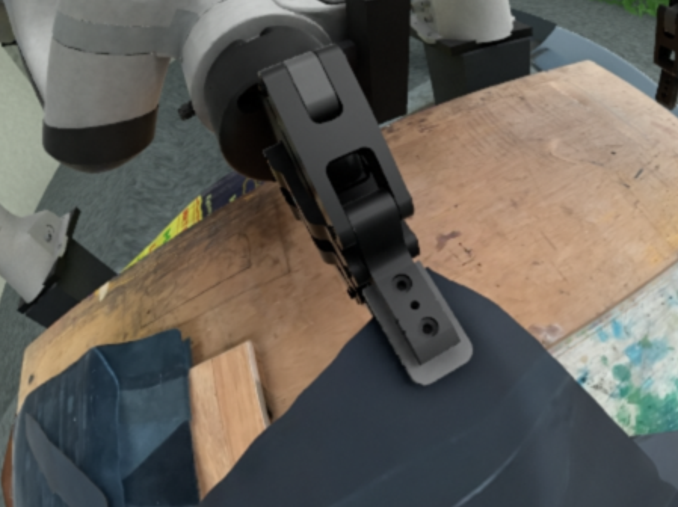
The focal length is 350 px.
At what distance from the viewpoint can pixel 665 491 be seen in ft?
0.222

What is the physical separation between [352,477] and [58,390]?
1.243 ft

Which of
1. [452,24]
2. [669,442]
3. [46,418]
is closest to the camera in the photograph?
[669,442]

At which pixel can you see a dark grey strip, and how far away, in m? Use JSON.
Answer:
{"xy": [82, 497], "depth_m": 0.191}

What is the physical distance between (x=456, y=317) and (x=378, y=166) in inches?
2.20

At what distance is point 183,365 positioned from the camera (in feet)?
0.902

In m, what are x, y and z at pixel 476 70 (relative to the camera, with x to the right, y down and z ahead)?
(0.215, -0.304, 0.488)

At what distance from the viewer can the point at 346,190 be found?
4.80 inches

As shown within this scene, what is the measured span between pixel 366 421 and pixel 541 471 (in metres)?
0.062

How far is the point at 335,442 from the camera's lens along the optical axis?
10.0cm

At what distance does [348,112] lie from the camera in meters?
0.094

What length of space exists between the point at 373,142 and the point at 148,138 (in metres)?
0.225

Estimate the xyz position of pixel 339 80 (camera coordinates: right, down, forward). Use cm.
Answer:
(-0.1, -4.9, 9.2)

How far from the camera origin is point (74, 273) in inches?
22.83

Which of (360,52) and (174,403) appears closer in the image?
(360,52)

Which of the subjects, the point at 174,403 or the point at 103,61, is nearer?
the point at 103,61

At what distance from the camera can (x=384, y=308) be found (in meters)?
0.111

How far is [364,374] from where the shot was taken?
10.8 cm
